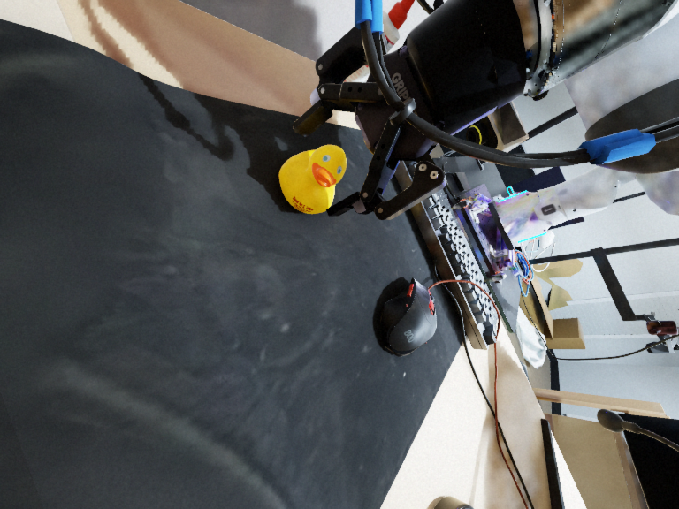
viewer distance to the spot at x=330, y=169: 19 cm.
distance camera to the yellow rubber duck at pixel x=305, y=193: 21 cm.
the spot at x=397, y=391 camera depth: 24 cm.
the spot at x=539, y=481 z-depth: 41 cm.
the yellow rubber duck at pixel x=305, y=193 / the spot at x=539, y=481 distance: 67 cm.
